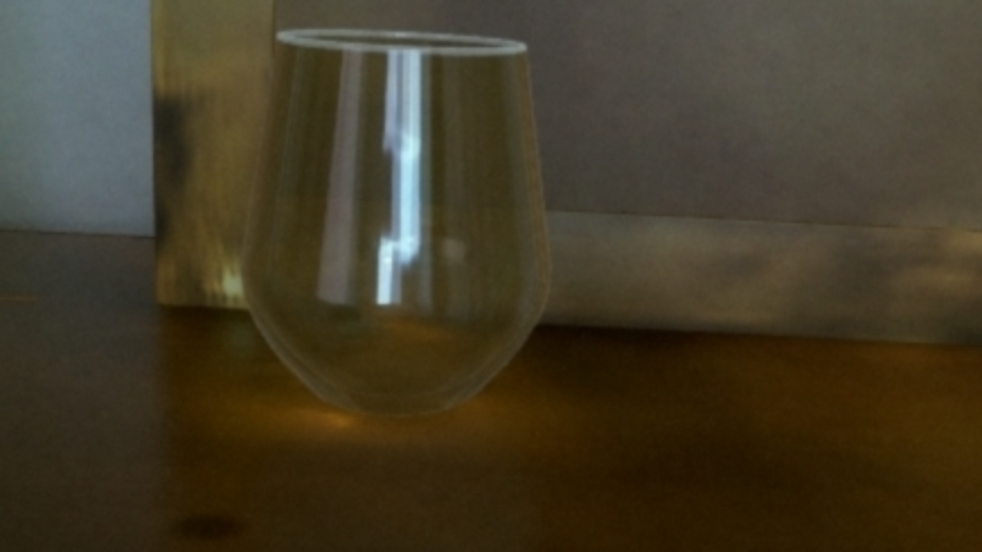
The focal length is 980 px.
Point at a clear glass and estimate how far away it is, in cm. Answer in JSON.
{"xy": [372, 289], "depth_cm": 25.4}
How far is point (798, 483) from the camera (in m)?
0.262
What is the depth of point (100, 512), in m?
0.230
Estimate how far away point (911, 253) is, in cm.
36.7
